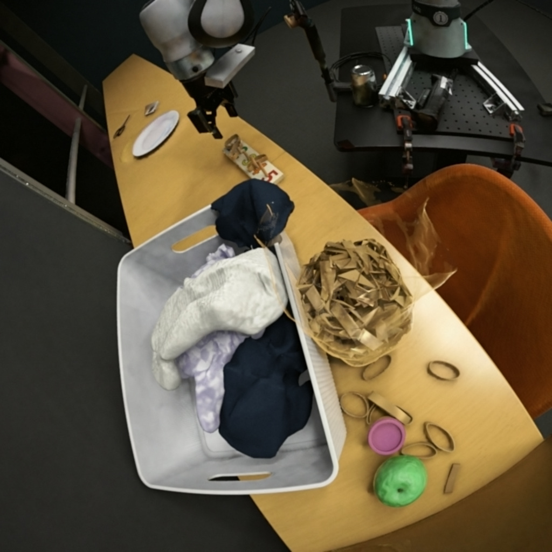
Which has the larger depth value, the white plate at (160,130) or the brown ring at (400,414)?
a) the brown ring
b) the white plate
b
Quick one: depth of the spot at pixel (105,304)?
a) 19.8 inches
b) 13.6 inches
a
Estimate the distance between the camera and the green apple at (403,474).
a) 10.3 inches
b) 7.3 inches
a
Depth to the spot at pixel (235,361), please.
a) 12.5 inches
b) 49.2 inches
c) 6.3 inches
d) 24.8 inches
a
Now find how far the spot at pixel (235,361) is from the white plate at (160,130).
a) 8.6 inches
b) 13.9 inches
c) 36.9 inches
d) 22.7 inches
c
